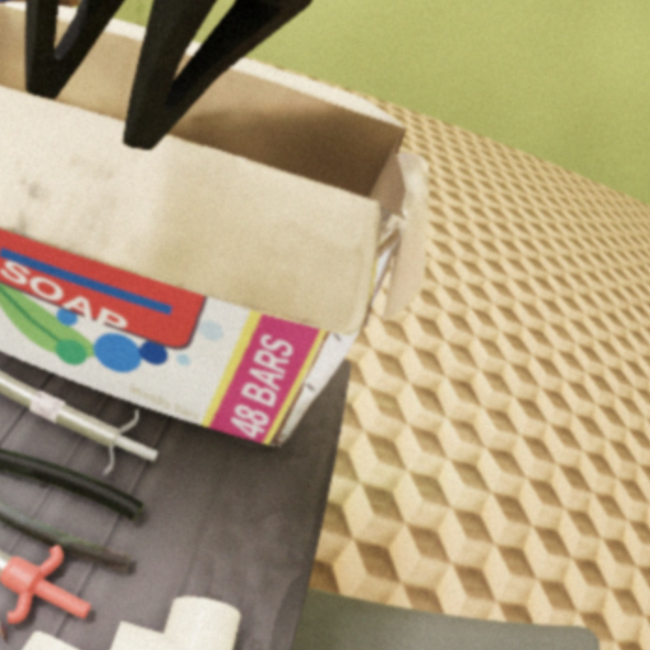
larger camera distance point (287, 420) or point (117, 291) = point (287, 420)
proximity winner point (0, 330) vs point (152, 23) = point (152, 23)
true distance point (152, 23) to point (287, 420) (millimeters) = 295
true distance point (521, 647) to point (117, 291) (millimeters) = 616
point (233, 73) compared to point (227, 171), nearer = point (227, 171)
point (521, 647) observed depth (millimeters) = 574
